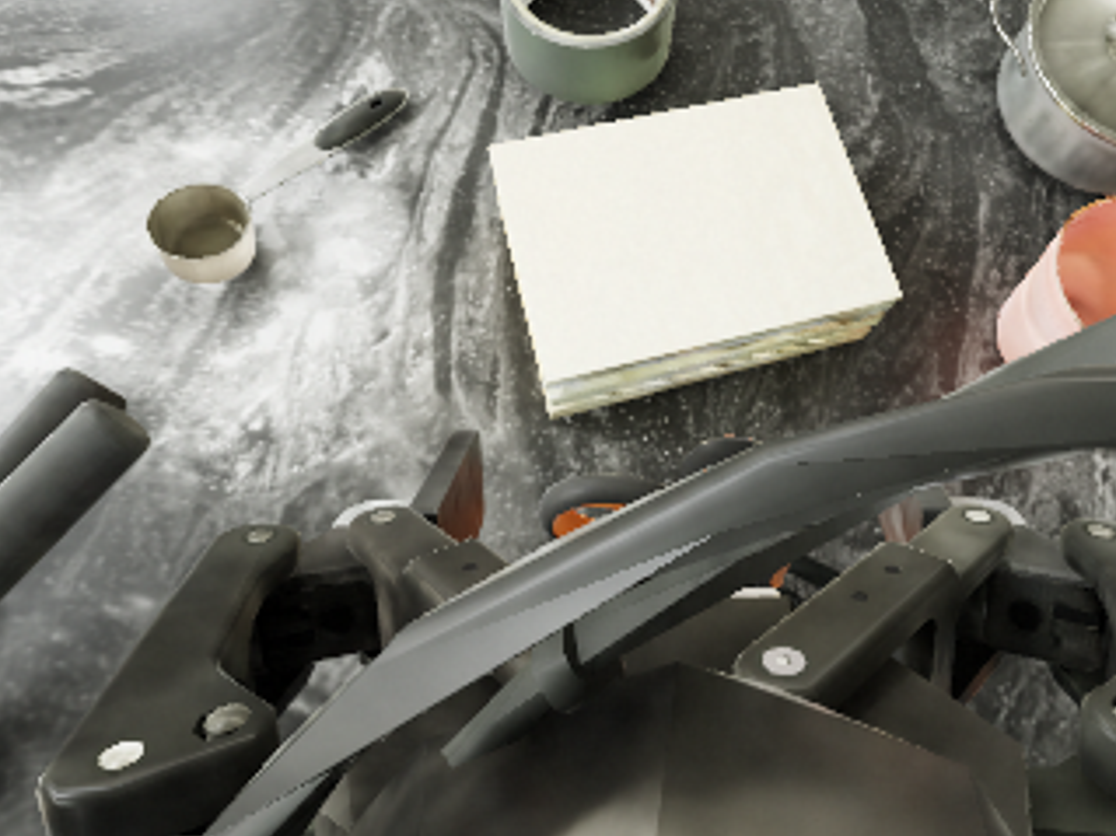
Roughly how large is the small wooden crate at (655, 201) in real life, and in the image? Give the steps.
Actual span ≈ 15.6 cm
Edge pixels: (518, 283), (863, 200)
Span in pixels = √((863 − 518)² + (283 − 200)²) = 355 px
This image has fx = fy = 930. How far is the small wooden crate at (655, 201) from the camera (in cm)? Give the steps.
Depth = focal length × actual span / span in pixels = 930 × 15.6 / 355 = 40.9 cm
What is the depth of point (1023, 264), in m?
0.477
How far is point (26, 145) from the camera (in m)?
0.447
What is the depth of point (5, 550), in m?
0.320
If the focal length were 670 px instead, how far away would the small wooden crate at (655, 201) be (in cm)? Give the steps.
Depth = focal length × actual span / span in pixels = 670 × 15.6 / 355 = 29.4 cm
